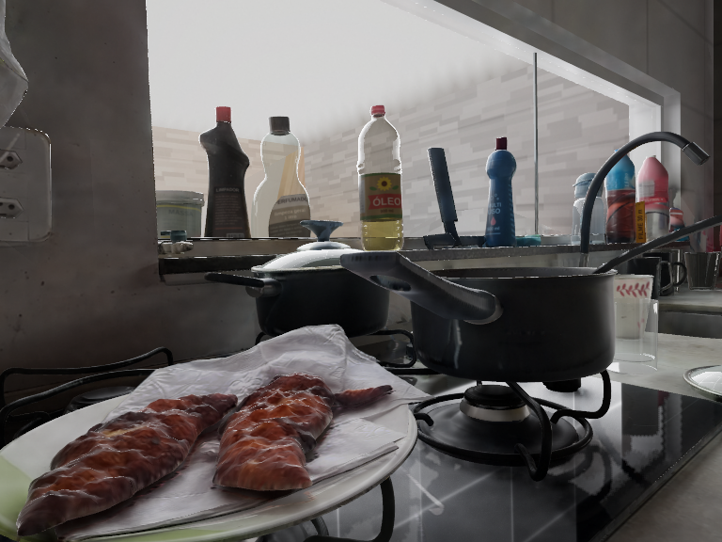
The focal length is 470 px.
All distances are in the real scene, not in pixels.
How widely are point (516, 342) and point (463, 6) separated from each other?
969 millimetres

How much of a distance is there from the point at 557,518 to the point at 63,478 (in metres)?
0.248

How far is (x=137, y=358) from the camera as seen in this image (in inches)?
18.10

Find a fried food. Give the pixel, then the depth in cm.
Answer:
[305,411], 22.7 cm

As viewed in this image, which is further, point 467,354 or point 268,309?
point 268,309

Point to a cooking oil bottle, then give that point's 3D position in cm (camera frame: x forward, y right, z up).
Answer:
(383, 217), at (81.3, 3.8, 9.2)

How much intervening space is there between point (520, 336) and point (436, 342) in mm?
61

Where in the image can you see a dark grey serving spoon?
(714, 223)

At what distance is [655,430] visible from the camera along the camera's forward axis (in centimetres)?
38.7

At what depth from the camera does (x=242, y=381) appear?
288mm

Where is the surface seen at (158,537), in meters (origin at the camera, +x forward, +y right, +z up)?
(0.139, -0.060, -0.079)

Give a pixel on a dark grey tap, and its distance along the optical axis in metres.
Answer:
(703, 155), 0.863 metres

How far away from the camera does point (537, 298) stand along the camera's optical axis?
0.311 meters

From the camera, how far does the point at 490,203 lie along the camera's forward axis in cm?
105.1

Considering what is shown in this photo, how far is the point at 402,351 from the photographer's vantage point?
718 millimetres

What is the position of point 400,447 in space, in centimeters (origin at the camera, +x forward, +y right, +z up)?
(19.7, 1.6, -7.4)

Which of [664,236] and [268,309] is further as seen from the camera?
[268,309]

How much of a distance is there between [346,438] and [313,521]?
0.224 feet

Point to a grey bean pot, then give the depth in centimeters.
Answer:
(541,310), 31.3 centimeters

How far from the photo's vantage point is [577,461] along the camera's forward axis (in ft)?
1.101

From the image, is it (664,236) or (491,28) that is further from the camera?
(491,28)

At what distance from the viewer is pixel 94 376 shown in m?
0.394
